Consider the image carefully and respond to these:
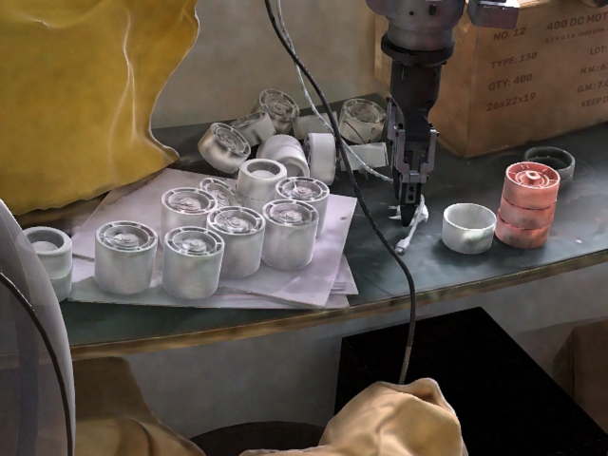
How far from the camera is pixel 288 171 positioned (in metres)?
1.231

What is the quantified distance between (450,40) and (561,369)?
89.9 cm

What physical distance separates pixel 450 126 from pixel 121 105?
0.417 meters

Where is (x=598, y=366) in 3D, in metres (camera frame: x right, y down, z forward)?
(0.452, 0.212, 1.727)

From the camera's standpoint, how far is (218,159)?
1.229 meters

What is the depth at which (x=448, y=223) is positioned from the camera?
113.7 centimetres

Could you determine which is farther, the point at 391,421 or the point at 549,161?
the point at 549,161

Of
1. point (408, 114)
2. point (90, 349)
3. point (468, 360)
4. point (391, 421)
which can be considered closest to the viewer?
point (90, 349)

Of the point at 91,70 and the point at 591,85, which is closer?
the point at 91,70

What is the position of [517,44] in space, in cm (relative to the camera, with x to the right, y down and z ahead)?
(23.6, -20.4, 125.0)

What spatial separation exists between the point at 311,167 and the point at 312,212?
0.441 feet

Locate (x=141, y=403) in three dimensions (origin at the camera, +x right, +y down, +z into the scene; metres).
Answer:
(-0.175, 0.188, 1.210)

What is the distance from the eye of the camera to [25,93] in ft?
3.220

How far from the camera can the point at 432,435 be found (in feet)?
3.461

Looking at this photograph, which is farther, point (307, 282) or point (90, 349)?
point (307, 282)

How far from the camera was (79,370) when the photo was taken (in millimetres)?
1233

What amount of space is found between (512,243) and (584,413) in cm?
45.1

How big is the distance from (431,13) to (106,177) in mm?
354

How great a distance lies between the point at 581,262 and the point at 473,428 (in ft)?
2.276

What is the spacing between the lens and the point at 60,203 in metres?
1.096

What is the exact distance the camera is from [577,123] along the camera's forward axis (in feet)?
4.472

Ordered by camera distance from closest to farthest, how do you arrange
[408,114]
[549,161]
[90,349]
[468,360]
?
[90,349], [408,114], [549,161], [468,360]

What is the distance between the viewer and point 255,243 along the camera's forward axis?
1.048 metres
